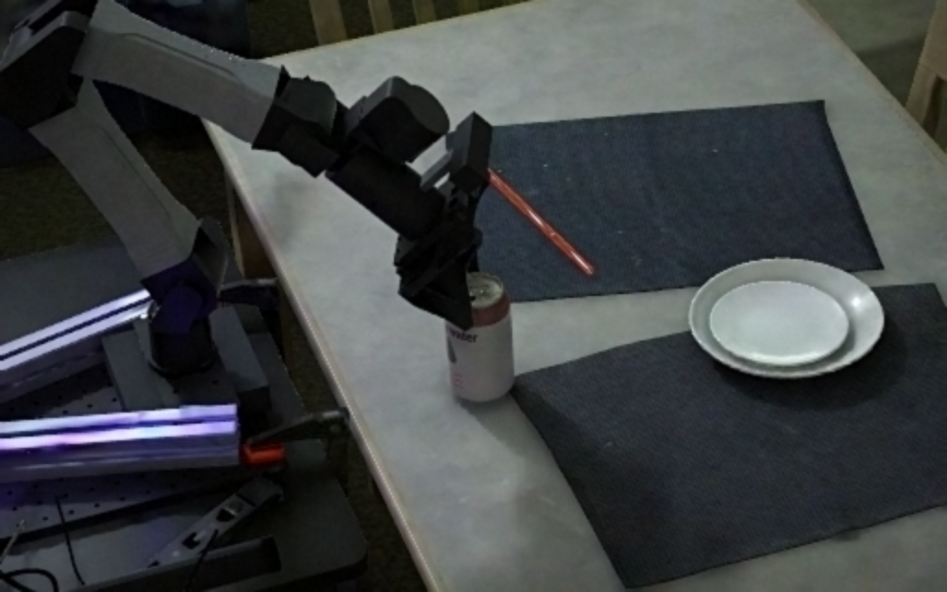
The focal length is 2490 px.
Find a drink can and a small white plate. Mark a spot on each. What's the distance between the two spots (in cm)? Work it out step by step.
Drink can: at (485, 370), depth ≈ 243.3 cm
Small white plate: at (799, 320), depth ≈ 252.7 cm
Offset in the image plane ≈ 32.4 cm
Depth offset = 252.7 − 243.3 = 9.4 cm
Straight-line distance = √(offset in the image plane² + depth offset²) = √(32.4² + 9.4²) = 33.7 cm
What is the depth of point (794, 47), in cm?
296.9
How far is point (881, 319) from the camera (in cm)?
250.0
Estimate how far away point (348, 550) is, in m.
2.336
